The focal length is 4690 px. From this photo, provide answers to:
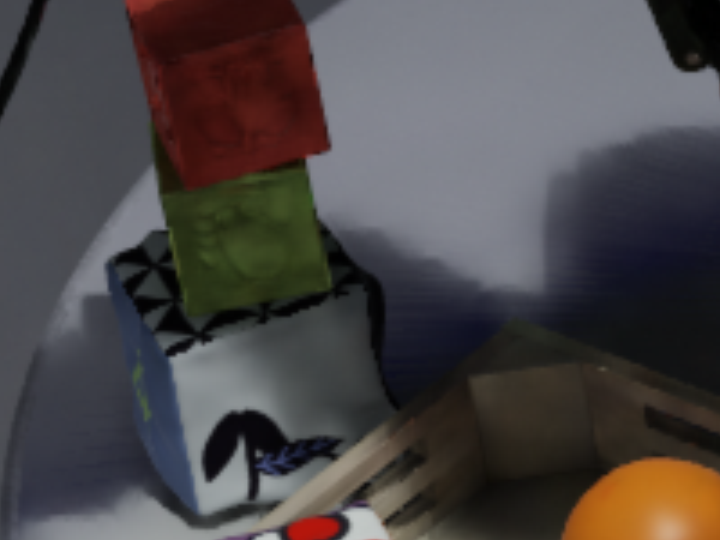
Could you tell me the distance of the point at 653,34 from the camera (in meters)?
1.965

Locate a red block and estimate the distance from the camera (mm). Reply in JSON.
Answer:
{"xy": [210, 45], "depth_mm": 1654}

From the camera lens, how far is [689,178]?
6.140 ft

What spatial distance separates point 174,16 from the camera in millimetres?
1674

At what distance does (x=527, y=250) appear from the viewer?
6.065 feet

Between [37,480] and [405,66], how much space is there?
294 millimetres

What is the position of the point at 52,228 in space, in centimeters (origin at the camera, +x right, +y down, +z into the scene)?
(-15.4, -2.1, 237.3)

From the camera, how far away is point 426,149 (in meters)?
1.920

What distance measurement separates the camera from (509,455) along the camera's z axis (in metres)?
1.715

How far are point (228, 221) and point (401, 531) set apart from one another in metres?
0.128

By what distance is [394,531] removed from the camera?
169.4cm

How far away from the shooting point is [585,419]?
1.706 m

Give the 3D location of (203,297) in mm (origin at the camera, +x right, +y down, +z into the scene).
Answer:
(-56, 10, 1702)
